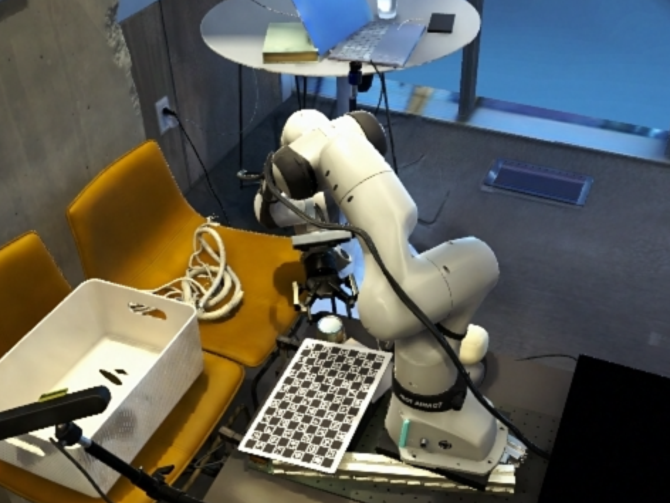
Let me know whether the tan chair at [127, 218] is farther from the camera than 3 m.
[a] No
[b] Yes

a

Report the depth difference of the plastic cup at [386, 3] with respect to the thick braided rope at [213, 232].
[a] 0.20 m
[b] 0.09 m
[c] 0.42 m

c

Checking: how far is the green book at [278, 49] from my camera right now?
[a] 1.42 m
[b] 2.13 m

b

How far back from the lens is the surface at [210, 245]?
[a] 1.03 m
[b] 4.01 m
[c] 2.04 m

c

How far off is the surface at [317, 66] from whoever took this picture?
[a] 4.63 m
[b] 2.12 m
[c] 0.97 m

b

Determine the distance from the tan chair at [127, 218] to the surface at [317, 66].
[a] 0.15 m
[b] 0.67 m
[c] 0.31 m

b

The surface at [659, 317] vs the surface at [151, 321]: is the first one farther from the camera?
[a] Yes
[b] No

a

